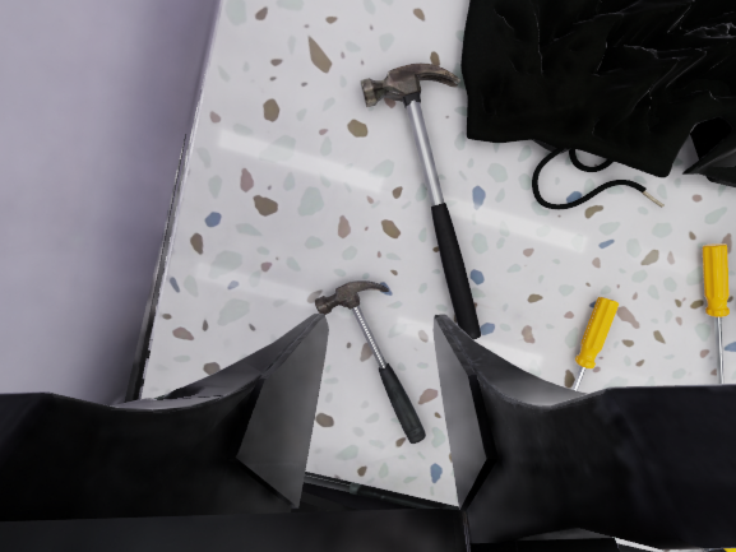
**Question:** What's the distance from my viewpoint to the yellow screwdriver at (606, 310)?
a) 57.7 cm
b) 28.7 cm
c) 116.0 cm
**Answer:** b

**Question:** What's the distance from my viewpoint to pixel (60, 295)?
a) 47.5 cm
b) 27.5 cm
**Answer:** b

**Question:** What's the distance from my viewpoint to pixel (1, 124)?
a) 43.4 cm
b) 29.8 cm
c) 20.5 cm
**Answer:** c

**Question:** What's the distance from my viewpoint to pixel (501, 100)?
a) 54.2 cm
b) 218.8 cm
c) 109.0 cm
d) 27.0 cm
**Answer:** d

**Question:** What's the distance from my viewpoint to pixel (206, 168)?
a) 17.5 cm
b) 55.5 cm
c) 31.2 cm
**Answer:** c

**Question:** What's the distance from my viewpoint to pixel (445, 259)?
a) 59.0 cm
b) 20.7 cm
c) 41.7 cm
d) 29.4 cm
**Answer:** d

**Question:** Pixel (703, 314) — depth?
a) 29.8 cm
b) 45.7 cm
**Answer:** a

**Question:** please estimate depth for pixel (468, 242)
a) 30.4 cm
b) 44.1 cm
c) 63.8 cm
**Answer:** a

